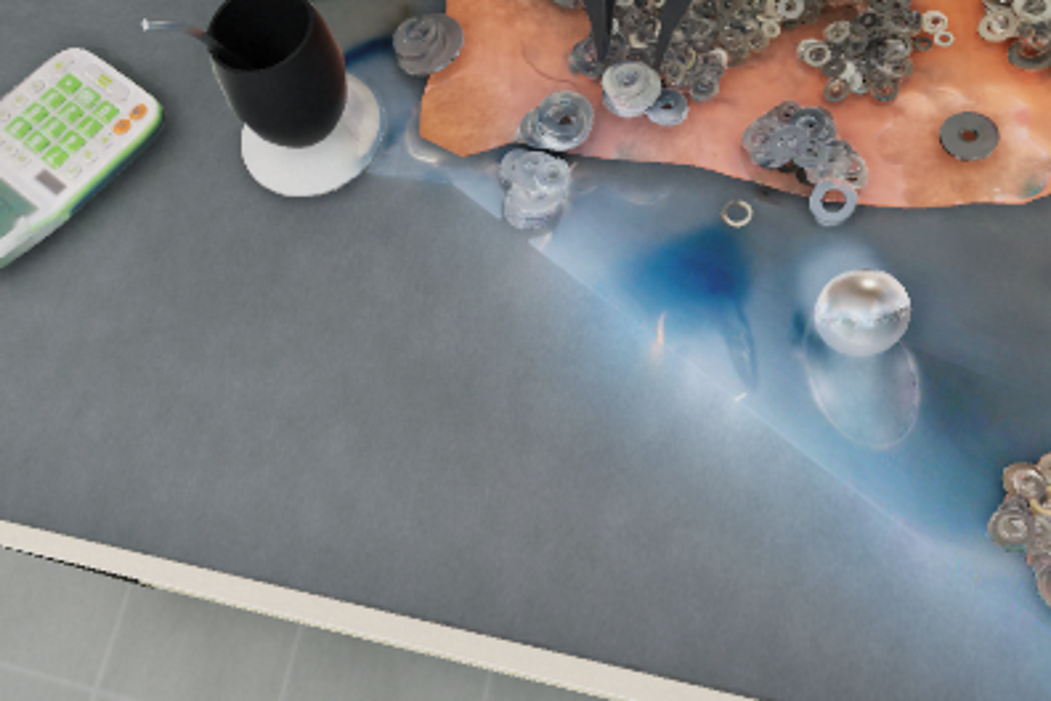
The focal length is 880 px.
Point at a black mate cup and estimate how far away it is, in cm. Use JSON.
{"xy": [314, 102], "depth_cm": 58.3}
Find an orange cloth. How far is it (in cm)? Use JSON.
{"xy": [481, 102], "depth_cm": 64.7}
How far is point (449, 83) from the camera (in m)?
0.657
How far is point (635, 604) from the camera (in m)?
0.516
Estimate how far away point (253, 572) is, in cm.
56.6
